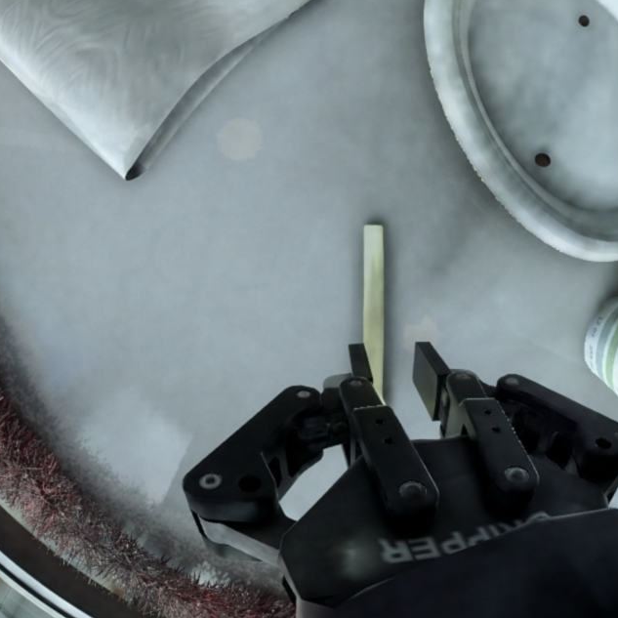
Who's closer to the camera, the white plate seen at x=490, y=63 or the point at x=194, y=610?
The white plate seen at x=490, y=63.

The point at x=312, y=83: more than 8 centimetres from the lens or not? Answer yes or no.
Yes.

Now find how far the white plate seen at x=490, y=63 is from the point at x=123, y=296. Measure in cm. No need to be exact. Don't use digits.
Twenty-four centimetres.

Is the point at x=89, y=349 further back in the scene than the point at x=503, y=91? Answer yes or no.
Yes.

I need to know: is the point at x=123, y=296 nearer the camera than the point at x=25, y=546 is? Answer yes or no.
Yes.

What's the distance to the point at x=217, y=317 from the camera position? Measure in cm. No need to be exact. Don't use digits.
Nineteen centimetres.

